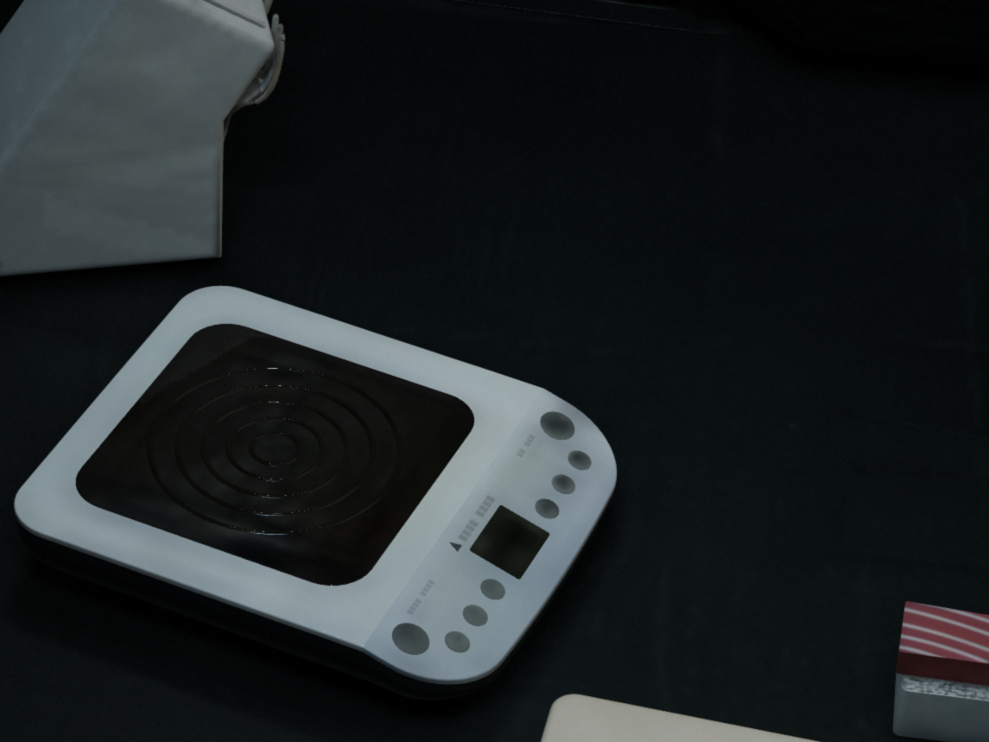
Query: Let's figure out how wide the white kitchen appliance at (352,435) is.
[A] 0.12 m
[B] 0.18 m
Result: [B]
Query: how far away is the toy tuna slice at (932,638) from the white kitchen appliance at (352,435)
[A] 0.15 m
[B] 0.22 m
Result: [B]
